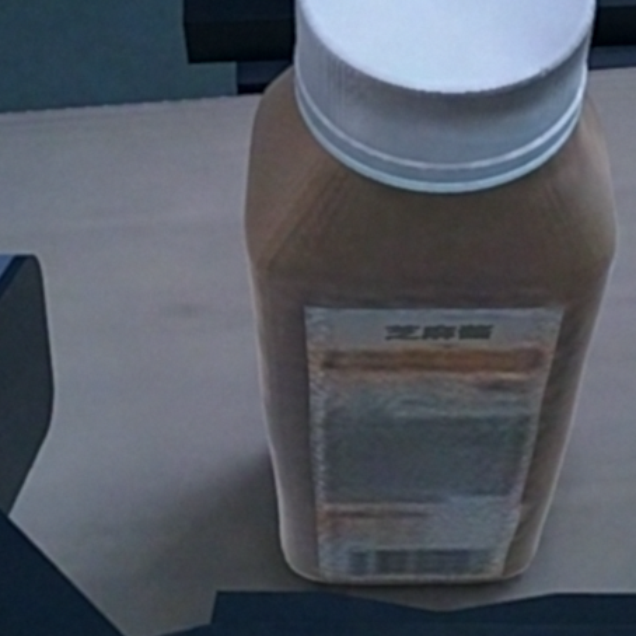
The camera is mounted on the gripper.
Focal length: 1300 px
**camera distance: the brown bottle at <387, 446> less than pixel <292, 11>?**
Yes

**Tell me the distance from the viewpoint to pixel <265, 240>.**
199 millimeters

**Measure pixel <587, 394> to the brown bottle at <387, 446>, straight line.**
107 millimeters

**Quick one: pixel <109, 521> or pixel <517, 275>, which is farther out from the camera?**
Pixel <109, 521>

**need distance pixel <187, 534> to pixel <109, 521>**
19 millimeters

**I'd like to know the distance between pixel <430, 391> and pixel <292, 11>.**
208 millimeters

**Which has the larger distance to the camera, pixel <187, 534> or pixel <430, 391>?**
Pixel <187, 534>

